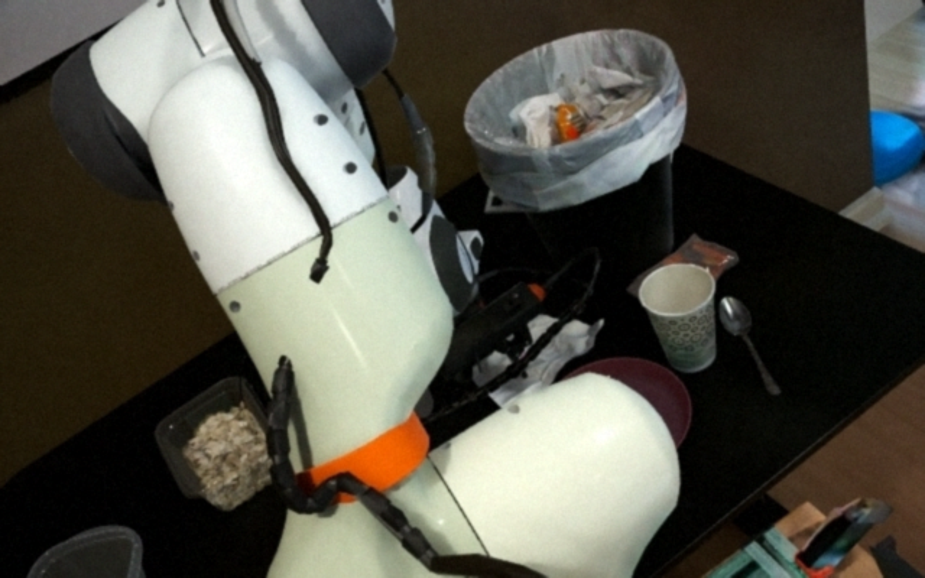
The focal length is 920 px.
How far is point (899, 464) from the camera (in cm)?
174.9
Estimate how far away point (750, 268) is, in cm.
122.3
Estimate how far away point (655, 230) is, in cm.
122.5
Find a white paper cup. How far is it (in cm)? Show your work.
Location: (691, 302)
Edge pixels: (677, 262), (677, 369)
Size in the image = 369 - 262 = 107 px
True size ≈ 13.2 cm
Depth = focal length × true size / size in the image = 920 × 13.2 / 107 = 113.5 cm
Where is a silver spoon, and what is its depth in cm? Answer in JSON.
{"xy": [736, 325], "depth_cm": 115.4}
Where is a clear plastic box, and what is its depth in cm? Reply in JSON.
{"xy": [230, 494], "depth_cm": 119.1}
